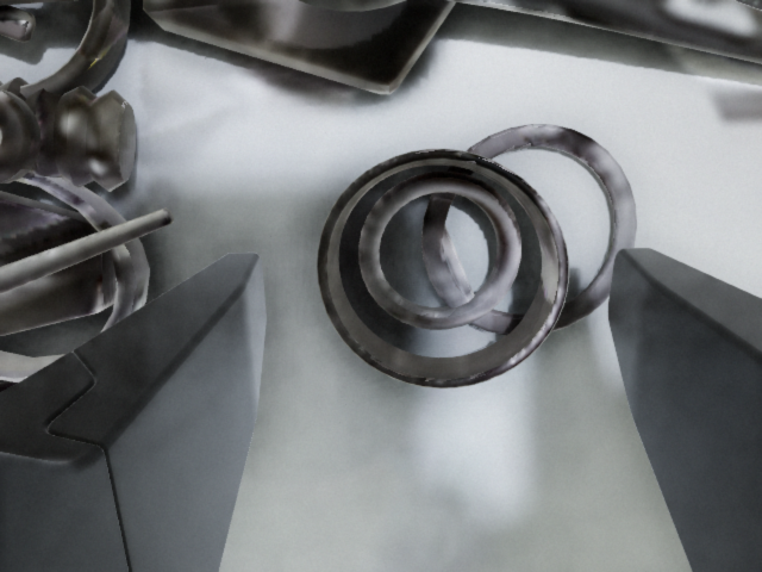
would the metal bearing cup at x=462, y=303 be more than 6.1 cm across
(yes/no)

No.

